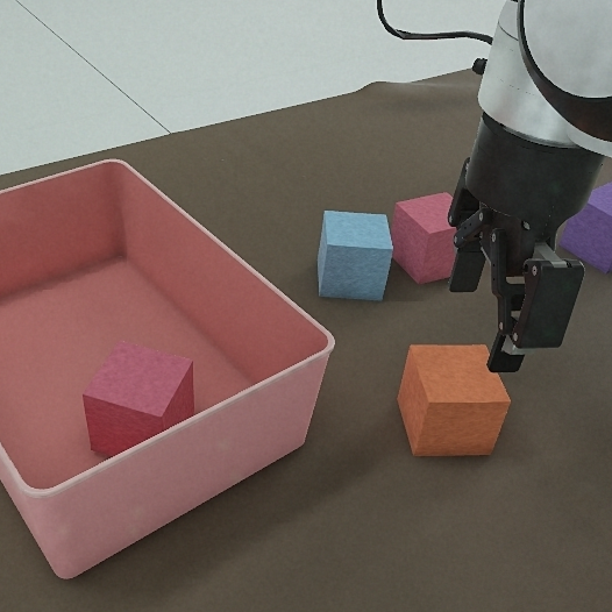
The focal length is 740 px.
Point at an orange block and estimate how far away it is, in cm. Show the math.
Location: (432, 411)
Edge pixels: (452, 345), (454, 455)
Size in the image = sqrt((454 - 452)^2 + (455 - 345)^2) = 110 px
Real size ≈ 8.6 cm
Distance = focal length * real size / size in the image = 740 * 8.6 / 110 = 57.9 cm
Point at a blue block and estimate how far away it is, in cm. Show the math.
Location: (357, 248)
Edge pixels: (352, 298), (358, 213)
Size in the image = sqrt((358 - 352)^2 + (298 - 213)^2) = 85 px
Real size ≈ 8.5 cm
Distance = focal length * real size / size in the image = 740 * 8.5 / 85 = 74.0 cm
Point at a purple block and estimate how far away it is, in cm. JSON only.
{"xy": [611, 244], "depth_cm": 75.2}
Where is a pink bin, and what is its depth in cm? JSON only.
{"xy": [80, 234], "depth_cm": 72.5}
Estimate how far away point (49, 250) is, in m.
0.712
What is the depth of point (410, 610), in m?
0.480
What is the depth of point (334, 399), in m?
0.622
